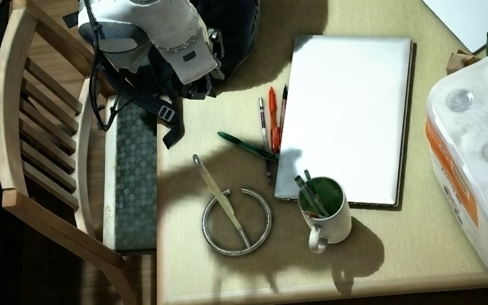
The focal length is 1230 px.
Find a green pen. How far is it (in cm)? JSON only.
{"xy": [235, 141], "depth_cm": 240.0}
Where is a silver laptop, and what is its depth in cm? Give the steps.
Location: (344, 86)
Opposite edges: (285, 113), (405, 124)
Span in pixels = sqrt((405 - 285)**2 + (124 - 113)**2) = 121 px
Physical span ~ 23.3 cm
Depth = focal length * physical span / span in pixels = 1230 * 23.3 / 121 = 236.9 cm
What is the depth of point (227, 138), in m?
2.407
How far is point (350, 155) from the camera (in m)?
2.330
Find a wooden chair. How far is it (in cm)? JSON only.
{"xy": [138, 197], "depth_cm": 274.7}
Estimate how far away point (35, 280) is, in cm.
323.2
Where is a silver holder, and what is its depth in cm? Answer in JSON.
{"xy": [201, 168], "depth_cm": 206.1}
